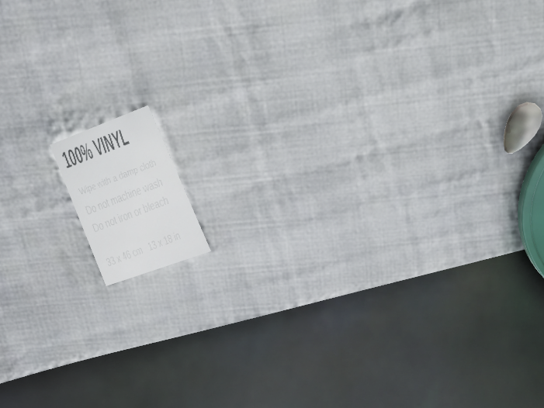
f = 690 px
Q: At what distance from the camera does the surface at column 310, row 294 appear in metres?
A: roughly 0.286 metres
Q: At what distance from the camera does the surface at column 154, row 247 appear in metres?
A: roughly 0.282 metres
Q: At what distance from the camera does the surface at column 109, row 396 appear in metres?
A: roughly 0.306 metres
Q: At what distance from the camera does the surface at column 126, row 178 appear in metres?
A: roughly 0.274 metres
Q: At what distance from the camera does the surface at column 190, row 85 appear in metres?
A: roughly 0.263 metres
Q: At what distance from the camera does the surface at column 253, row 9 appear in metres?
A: roughly 0.254 metres
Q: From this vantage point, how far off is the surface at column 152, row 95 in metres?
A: roughly 0.264 metres
